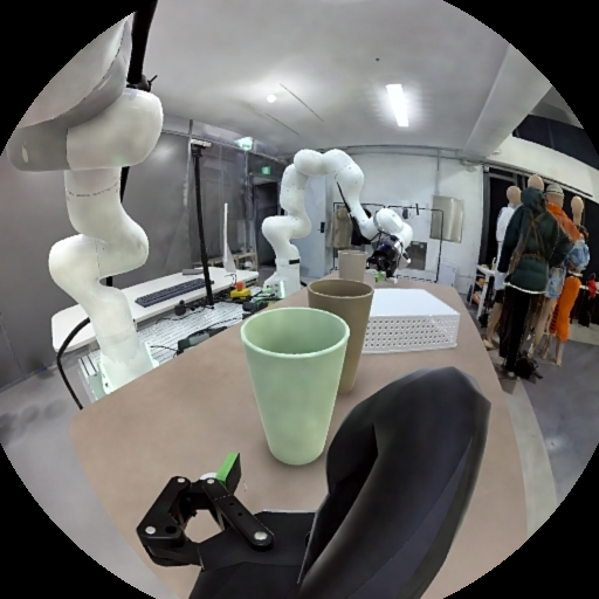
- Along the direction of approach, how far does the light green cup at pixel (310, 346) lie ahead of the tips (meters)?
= 0.062
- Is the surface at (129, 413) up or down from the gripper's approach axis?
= down
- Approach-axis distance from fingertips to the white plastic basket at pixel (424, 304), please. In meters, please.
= 0.290
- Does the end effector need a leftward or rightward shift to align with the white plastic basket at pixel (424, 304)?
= right
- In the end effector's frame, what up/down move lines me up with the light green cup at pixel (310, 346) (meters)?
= up 0.092
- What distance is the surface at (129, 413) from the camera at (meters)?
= 0.244
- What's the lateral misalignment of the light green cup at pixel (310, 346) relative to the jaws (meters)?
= right 0.015
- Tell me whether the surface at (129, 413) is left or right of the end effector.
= left
